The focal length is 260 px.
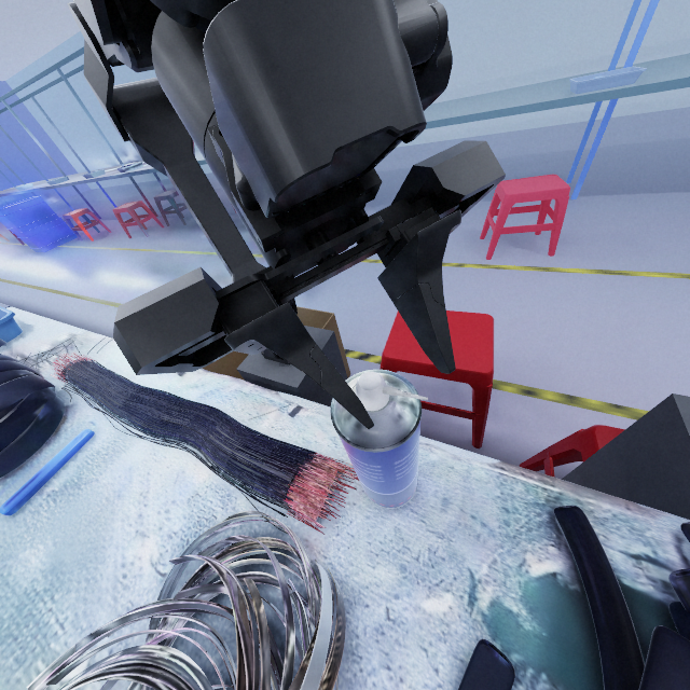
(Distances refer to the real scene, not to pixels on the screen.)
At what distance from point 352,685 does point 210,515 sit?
20.9 centimetres

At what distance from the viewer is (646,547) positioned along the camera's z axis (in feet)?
0.75

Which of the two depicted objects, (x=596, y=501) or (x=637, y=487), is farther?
(x=637, y=487)

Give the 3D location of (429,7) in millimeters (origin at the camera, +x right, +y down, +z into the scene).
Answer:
(21, -82, 62)

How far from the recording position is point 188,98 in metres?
0.11

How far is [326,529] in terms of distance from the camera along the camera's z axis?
27.9cm

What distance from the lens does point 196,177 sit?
328mm

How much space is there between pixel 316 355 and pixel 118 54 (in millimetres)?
210

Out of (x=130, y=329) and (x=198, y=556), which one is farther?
(x=198, y=556)

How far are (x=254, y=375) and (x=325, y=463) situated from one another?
8.74 inches

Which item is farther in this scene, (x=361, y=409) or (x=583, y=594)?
(x=583, y=594)

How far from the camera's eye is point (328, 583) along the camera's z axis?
0.723ft

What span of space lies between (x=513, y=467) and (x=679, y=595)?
125 mm

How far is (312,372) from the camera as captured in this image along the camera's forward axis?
11.7 centimetres

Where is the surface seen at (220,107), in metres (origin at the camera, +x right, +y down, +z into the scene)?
(-0.033, -0.062, 0.067)

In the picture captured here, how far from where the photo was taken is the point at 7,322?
700 millimetres

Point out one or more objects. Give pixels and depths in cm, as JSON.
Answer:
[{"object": "wire sheaf", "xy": [273, 491], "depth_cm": 30.9}, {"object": "blue bar", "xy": [18, 501], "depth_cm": 35.9}]

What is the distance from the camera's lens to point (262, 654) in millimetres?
190
